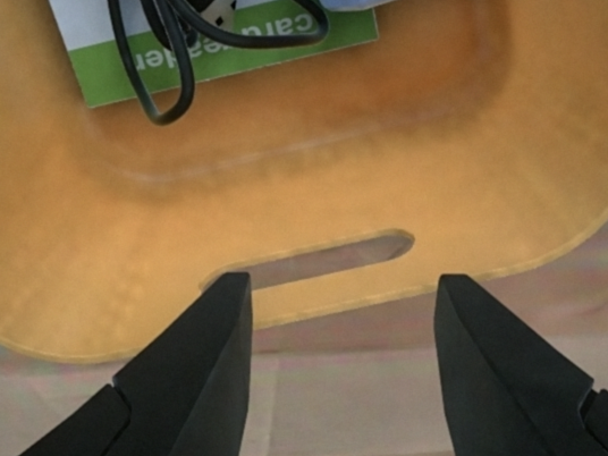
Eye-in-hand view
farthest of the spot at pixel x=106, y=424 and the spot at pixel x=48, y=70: spot at pixel x=48, y=70
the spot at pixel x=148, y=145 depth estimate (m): 0.212
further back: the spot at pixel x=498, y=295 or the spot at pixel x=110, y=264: spot at pixel x=498, y=295
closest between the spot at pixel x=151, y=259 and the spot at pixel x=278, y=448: spot at pixel x=151, y=259
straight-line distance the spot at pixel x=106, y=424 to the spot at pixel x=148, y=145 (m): 0.147
